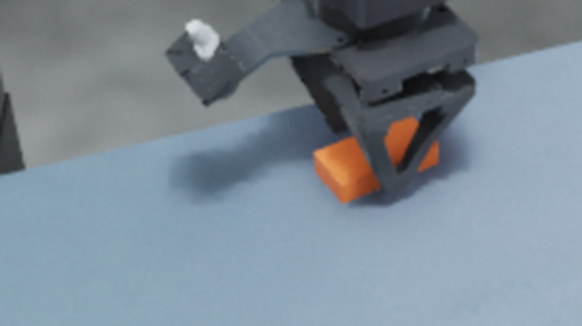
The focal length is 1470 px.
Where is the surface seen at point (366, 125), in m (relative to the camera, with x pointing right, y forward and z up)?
(0.036, 0.697, 0.018)

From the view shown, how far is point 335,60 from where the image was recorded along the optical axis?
708mm

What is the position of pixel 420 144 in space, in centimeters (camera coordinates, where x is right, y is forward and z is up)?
(6.6, 74.7, 0.9)

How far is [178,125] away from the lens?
195.2cm

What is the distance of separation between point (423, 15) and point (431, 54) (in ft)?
0.085

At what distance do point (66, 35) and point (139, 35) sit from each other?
10.3 centimetres

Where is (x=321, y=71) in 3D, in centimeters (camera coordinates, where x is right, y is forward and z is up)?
(1.5, 72.1, 4.5)

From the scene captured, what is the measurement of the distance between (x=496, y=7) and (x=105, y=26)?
1.846 ft

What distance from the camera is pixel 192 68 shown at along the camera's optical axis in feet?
2.217

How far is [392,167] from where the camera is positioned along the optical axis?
2.459ft

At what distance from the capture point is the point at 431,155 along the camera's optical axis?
2.596ft

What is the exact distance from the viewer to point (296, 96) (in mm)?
1986

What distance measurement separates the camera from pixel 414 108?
70.6cm

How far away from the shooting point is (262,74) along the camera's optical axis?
2023mm

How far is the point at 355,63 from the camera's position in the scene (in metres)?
0.688
